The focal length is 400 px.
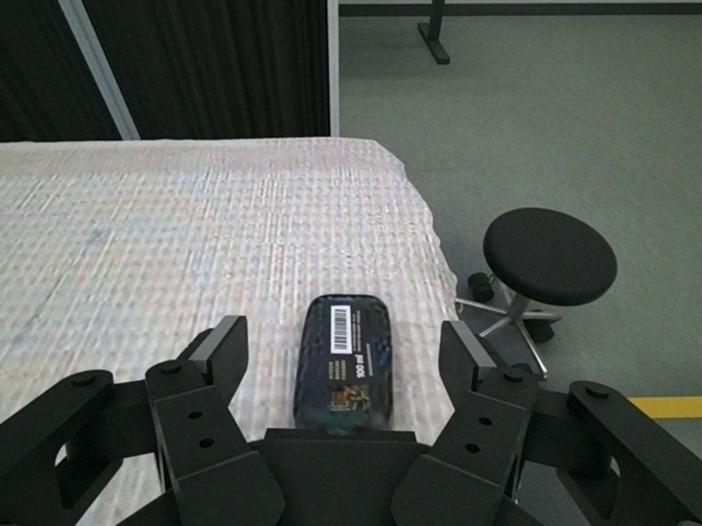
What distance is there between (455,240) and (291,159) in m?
1.039

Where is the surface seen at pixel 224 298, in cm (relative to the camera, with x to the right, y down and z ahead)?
(-8.1, 2.2, 25.3)

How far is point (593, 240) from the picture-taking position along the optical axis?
0.821 m

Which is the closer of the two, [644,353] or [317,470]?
[317,470]

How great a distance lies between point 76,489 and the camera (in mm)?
88

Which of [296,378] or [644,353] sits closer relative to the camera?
[296,378]

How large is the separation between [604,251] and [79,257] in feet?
2.864

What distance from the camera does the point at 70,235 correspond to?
0.289 meters

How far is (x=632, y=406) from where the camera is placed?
0.299 ft

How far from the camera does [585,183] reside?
5.077 ft

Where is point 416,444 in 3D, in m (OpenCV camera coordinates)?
(0.013, 0.036, 0.079)

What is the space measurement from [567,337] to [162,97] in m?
1.208

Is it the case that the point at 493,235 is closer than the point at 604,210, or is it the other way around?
the point at 493,235

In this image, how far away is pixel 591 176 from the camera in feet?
5.193

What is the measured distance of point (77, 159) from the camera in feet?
1.170

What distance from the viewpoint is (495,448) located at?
0.069 m

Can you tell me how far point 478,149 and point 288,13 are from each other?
1062 mm

